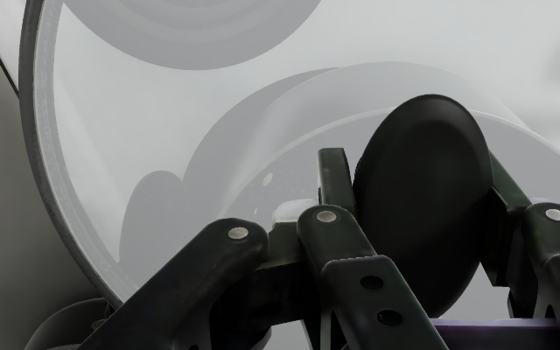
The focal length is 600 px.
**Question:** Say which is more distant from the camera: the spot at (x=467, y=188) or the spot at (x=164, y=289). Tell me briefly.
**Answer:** Probably the spot at (x=467, y=188).

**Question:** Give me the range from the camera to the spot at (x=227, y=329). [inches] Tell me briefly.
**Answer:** Roughly 5.0 inches.

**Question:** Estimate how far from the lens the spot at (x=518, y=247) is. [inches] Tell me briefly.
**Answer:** Depth: 5.2 inches.

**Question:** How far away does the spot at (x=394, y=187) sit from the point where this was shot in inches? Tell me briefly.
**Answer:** I'd say 5.5 inches.

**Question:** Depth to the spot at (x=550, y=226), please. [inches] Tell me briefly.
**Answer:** 4.7 inches.

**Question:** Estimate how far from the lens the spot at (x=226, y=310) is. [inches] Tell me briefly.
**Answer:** I'd estimate 4.9 inches.

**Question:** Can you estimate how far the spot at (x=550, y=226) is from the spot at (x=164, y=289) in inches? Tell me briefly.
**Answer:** Approximately 3.0 inches.

